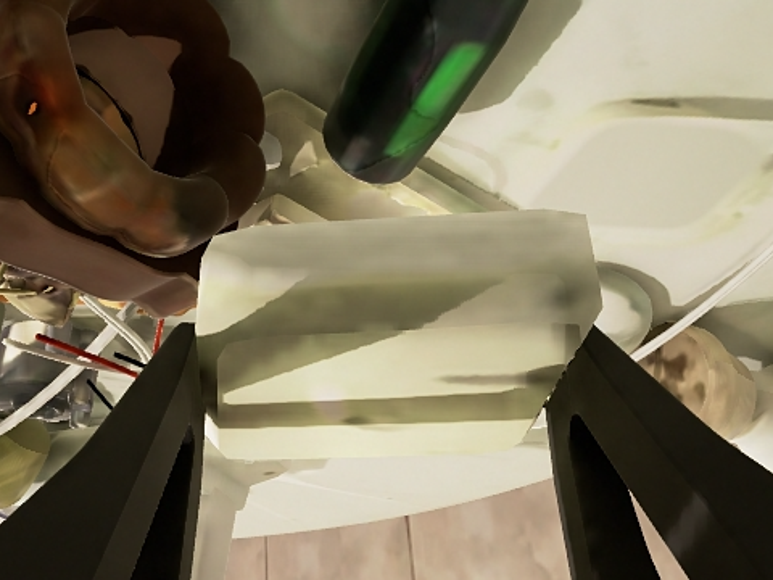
> Give the distance from the end effector fingertips to the brown stator.
A: 7.0 centimetres B: 15.2 centimetres C: 3.2 centimetres
A
